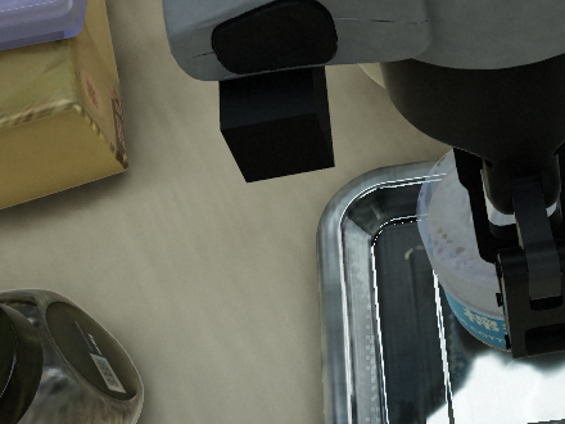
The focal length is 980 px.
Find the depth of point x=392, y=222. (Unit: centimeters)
It's about 48.2 cm away.

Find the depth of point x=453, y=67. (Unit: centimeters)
It's about 24.1 cm away.

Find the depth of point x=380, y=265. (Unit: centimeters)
It's about 47.2 cm away.

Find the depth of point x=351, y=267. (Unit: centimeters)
It's about 46.3 cm away.

